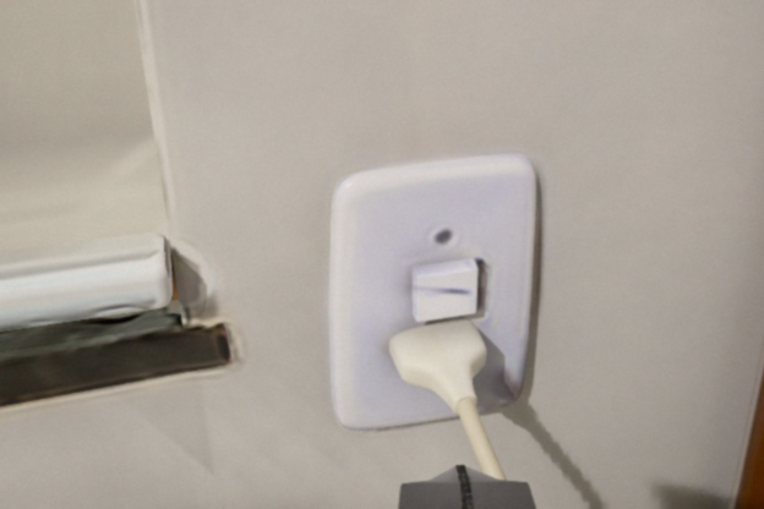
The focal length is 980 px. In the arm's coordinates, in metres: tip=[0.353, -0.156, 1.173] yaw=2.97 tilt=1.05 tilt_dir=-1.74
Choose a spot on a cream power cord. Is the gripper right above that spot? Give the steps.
Cream power cord: at (438, 348)
Where the gripper would land: below the picture
Error right in the picture ≈ -0.004 m
Error up in the picture ≈ 0.128 m
Picture right, in the arm's axes = (cos(yaw), sin(yaw)) = (cos(2.97), sin(2.97)) = (-0.985, 0.171)
Picture up, in the arm's axes = (-sin(yaw), cos(yaw)) = (-0.171, -0.985)
Move = error right × picture right + error up × picture up = -0.004 × (-0.985, 0.171) + 0.128 × (-0.171, -0.985) = (-0.018, -0.127) m
New position = tip + move = (0.353, -0.156) + (-0.018, -0.127) = (0.335, -0.283) m
Distance to move = √((-0.018)² + (-0.127)²) = 0.128 m
Lined up (within 0.02 m)? 0.128 ≥ 0.02, so no
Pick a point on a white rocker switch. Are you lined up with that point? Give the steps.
White rocker switch: at (440, 290)
Where the gripper would land: below the picture
Error right in the picture ≈ -0.004 m
Error up in the picture ≈ 0.137 m
Picture right, in the arm's axes = (cos(yaw), sin(yaw)) = (cos(2.97), sin(2.97)) = (-0.985, 0.171)
Picture up, in the arm's axes = (-sin(yaw), cos(yaw)) = (-0.171, -0.985)
Move = error right × picture right + error up × picture up = -0.004 × (-0.985, 0.171) + 0.137 × (-0.171, -0.985) = (-0.019, -0.136) m
New position = tip + move = (0.353, -0.156) + (-0.019, -0.136) = (0.334, -0.292) m
Distance to move = √((-0.019)² + (-0.136)²) = 0.137 m
Lined up (within 0.02 m)? 0.137 ≥ 0.02, so no
